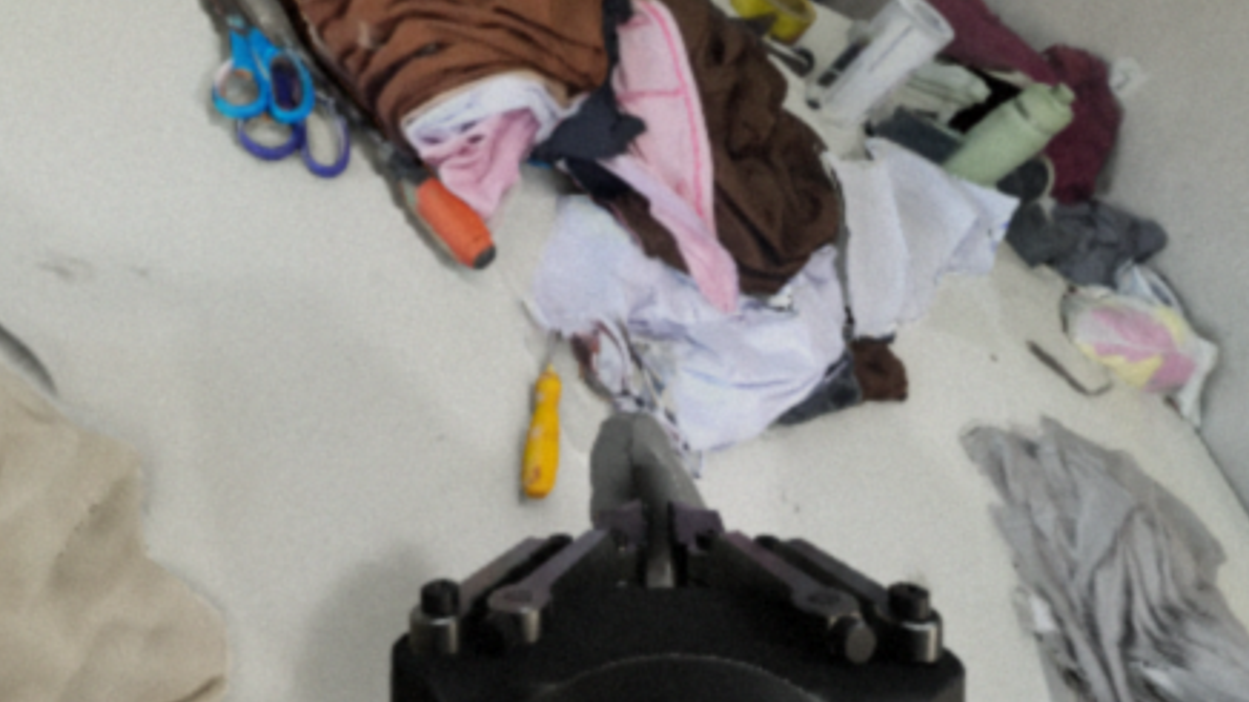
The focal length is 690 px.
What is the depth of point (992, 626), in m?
0.572
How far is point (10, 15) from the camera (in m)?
0.437
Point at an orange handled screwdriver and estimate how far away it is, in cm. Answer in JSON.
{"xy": [462, 244], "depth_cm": 48.0}
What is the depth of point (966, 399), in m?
0.738
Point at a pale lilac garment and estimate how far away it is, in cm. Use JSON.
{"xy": [582, 296], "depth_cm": 52.3}
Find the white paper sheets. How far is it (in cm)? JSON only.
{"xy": [915, 224], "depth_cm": 83.9}
